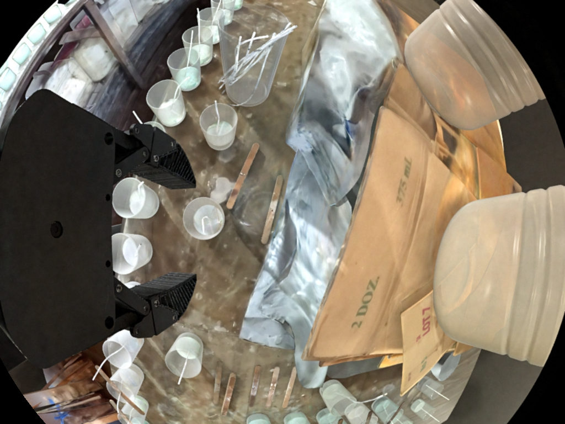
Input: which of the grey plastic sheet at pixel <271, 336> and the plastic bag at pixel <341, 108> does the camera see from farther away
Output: The grey plastic sheet is farther.
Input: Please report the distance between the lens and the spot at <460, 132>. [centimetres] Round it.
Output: 33 cm or so.
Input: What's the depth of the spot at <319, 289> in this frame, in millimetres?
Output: Estimated at 285 mm.
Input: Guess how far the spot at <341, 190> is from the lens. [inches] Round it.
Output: Approximately 11 in.
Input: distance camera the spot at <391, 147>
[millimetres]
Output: It's roughly 211 mm from the lens.
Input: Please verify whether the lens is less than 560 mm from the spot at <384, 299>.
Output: yep
